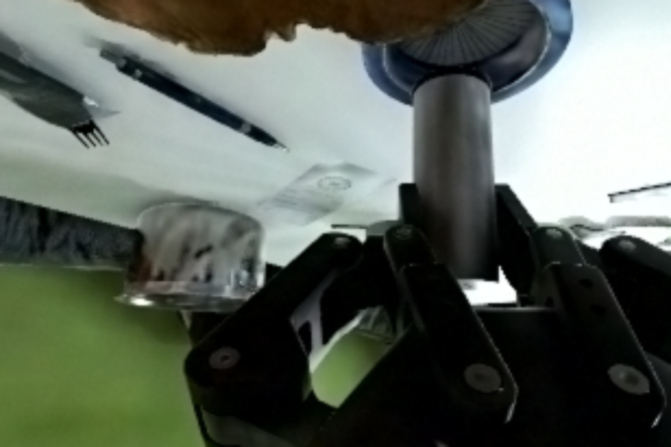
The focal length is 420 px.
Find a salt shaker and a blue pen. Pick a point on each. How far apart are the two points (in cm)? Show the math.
Salt shaker: pixel (438, 151), depth ≈ 15.3 cm
Blue pen: pixel (201, 105), depth ≈ 28.0 cm
Difference in the image plane ≈ 14.8 cm
Depth difference = 28.0 - 15.3 = 12.7 cm
Straight-line distance = √(difference in the image plane² + depth difference²) = √(14.8² + 12.7²) = 19.5 cm
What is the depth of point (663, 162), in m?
0.37
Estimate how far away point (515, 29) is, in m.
0.21
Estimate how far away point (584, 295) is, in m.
0.09
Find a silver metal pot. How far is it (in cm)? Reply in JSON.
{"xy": [218, 269], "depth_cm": 46.0}
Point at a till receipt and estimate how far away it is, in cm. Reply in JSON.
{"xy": [306, 199], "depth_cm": 46.3}
